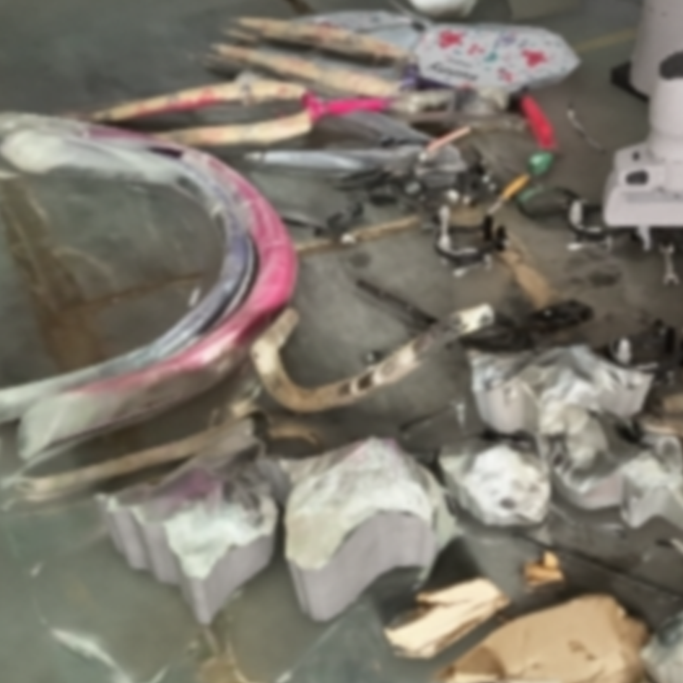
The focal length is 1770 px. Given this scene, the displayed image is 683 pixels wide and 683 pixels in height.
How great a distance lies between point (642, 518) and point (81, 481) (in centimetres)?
69.7

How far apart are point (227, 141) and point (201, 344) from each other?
56.1 centimetres

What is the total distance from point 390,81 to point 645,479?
1.051 meters

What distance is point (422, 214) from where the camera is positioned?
2678mm

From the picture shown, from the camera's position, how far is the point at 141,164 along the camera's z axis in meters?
2.779

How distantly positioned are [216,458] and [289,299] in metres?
0.350

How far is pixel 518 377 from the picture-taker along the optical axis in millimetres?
2246

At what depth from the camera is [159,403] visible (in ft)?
7.702

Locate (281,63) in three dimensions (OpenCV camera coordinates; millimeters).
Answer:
(-97, -459, 2993)

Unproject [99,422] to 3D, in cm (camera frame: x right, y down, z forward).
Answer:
(-31.1, 10.5, 231.6)

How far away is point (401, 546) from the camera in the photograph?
2065 millimetres

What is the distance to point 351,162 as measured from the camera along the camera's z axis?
109.50 inches

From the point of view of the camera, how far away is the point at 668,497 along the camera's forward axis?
6.863 ft

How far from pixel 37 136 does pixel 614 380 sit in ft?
3.511

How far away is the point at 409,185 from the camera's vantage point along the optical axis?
106.08 inches

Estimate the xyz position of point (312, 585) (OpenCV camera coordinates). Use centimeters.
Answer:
(-3.2, 27.3, 197.6)

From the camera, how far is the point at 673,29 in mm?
2840
